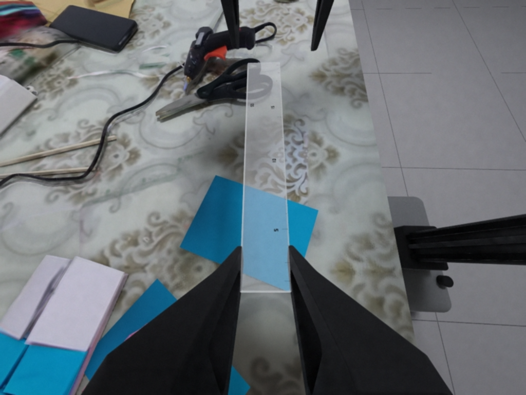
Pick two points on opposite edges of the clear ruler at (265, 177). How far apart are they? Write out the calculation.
Real span ≈ 3.0 cm
Endpoints: (243, 177), (285, 177)
Span in the image = 285 − 243 = 42 px
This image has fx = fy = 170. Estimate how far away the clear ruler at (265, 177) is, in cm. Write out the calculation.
Distance = focal length × real span / span in the image = 170 × 3.0 / 42 = 12.1 cm
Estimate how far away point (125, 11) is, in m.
0.376
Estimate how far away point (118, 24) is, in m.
0.350
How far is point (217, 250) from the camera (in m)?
0.213
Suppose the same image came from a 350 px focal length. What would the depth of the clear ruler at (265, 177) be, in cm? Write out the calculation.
Distance = focal length × real span / span in the image = 350 × 3.0 / 42 = 25.0 cm
